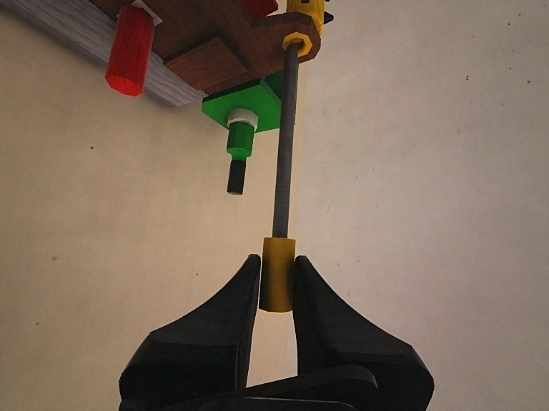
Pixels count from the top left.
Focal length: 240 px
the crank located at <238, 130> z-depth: 203 millimetres.
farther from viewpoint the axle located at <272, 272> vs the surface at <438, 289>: The surface at <438, 289>.
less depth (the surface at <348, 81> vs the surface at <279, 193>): The surface at <279, 193>.
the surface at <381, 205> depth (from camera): 392 millimetres.
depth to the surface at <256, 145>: 345 millimetres.
